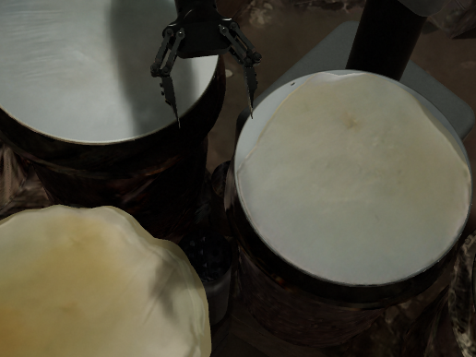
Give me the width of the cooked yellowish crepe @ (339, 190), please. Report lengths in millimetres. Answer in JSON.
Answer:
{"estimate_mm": 363}
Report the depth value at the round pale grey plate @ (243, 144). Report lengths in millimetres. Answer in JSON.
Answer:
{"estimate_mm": 1133}
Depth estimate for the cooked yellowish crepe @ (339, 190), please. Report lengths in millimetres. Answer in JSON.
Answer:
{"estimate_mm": 1123}
